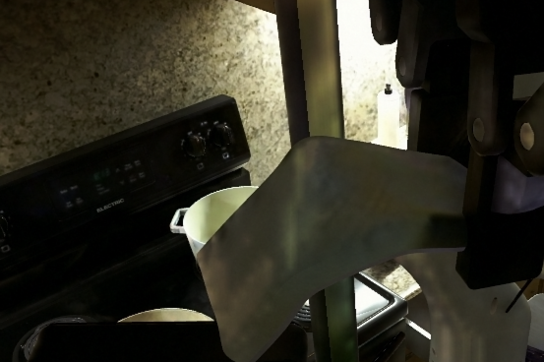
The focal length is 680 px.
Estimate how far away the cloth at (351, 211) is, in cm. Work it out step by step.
Actual size ≈ 7.9 cm
Opposite edges: (206, 289), (451, 158)
Size in the image = √((451 - 206)² + (289 - 158)²) = 278 px
Distance = focal length · actual size / size in the image = 680 · 7.9 / 278 = 19.3 cm
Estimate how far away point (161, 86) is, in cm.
161.3
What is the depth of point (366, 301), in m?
1.455
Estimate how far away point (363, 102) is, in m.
2.067
